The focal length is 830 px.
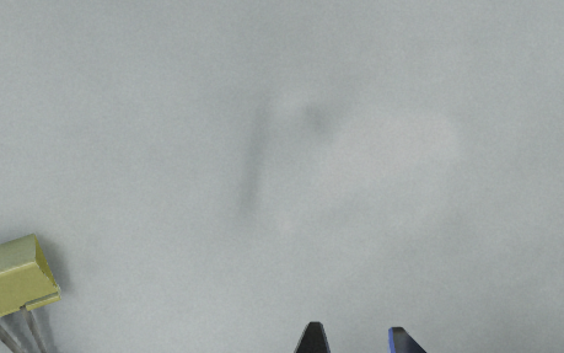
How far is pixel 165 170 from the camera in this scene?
18.6 centimetres

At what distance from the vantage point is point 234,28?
0.173 m

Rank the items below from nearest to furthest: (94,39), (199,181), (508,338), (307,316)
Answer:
(94,39), (199,181), (307,316), (508,338)

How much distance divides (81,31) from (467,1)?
83 mm

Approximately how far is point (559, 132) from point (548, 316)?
6.5 cm

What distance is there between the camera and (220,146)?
7.34 inches

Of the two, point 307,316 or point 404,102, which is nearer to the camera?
point 404,102

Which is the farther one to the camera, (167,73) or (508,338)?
(508,338)

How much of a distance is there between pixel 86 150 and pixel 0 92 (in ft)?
0.069

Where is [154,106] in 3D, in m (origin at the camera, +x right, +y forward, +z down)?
(-0.027, 0.177, -0.015)

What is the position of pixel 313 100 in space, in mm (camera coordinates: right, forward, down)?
(7, 186, -17)

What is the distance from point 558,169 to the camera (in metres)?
0.216

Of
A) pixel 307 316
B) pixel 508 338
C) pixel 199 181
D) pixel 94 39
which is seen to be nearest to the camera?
pixel 94 39

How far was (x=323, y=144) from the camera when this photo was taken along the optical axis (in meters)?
0.193

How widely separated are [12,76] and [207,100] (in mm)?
39

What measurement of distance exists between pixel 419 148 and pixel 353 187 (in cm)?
1.9

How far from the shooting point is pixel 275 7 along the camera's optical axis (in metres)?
0.173

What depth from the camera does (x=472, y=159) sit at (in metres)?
0.206

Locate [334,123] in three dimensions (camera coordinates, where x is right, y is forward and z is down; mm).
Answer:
(12, 191, -12)

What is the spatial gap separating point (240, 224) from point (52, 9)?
2.61 inches

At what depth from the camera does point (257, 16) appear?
17.3cm

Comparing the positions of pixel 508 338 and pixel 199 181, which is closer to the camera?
pixel 199 181

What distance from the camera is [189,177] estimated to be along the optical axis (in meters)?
0.189
